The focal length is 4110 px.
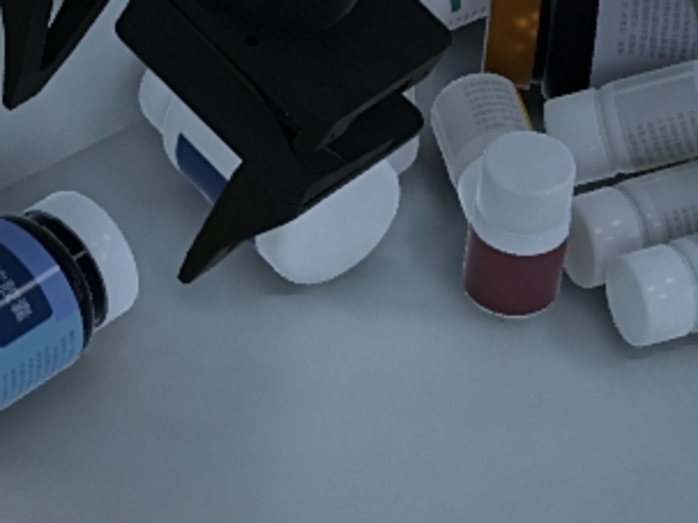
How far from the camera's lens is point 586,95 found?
4.365ft

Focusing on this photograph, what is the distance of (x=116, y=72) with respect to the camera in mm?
1328

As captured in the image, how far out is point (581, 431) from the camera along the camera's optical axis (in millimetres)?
1269

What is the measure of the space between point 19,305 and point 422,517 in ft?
0.45

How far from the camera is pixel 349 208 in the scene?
1.29 m

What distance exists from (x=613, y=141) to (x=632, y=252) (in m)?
0.04

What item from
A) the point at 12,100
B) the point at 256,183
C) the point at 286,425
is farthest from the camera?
the point at 286,425

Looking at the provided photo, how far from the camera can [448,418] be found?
1269 mm

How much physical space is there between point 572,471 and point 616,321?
0.210 ft

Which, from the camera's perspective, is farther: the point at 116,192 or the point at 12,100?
the point at 116,192

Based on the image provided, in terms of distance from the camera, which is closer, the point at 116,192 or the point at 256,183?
the point at 256,183

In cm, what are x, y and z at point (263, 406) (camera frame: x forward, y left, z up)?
(126.6, 2.6, -4.5)

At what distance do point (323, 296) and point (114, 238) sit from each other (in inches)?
3.25

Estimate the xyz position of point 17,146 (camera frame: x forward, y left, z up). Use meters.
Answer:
(1.316, 0.106, 0.037)

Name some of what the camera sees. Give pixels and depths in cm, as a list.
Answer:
- small white bottle [664, 97]: 131.9 cm

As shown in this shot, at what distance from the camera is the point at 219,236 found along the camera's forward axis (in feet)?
3.68

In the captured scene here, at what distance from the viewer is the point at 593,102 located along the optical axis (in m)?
1.33

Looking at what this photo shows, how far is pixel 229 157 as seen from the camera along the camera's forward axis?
4.232ft
